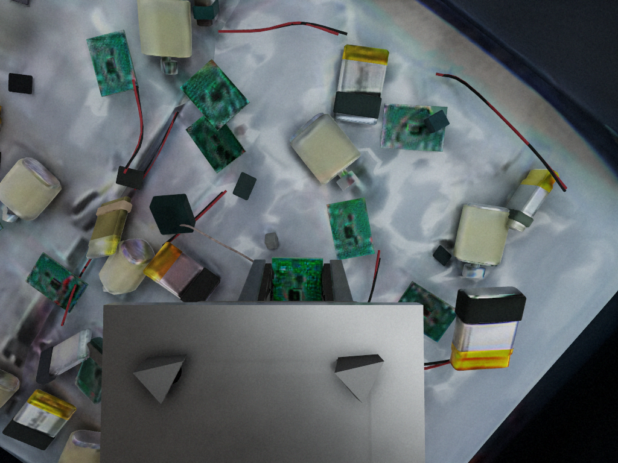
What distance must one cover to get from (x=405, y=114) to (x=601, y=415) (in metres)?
0.15

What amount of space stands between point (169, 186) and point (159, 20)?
0.07 m

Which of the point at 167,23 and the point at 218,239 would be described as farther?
the point at 218,239

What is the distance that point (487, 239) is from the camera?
0.604 ft

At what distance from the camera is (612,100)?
16.0cm

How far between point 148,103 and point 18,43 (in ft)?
0.22

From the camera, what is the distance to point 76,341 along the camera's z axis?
212mm

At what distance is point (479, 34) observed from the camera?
18.2cm

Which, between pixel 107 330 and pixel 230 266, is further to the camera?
pixel 230 266

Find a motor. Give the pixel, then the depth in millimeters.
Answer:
(483, 248), 185 millimeters

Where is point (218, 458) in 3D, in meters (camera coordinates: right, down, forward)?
(-0.007, 0.019, 0.036)

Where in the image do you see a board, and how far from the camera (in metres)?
[398,125], 0.189 metres

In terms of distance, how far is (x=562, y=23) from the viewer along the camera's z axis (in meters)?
0.14

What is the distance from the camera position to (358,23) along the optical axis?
0.609ft

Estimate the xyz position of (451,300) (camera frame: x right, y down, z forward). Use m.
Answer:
(0.065, 0.032, 0.201)

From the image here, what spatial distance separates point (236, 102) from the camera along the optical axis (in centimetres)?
19.4

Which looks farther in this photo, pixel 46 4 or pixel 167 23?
pixel 46 4

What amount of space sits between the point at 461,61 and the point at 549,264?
98 mm

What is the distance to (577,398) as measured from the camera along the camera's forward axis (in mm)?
204

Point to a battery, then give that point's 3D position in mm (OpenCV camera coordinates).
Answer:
(108,211), at (-90, -9, 197)
